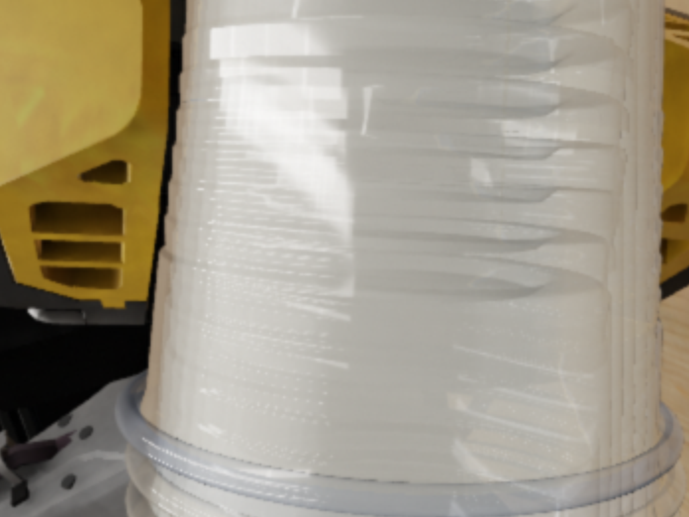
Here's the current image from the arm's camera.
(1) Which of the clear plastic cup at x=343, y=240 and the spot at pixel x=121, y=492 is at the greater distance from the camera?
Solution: The spot at pixel x=121, y=492.
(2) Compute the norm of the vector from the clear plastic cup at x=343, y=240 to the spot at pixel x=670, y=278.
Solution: 82 millimeters.
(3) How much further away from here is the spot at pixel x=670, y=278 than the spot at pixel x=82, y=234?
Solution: 25 millimeters.
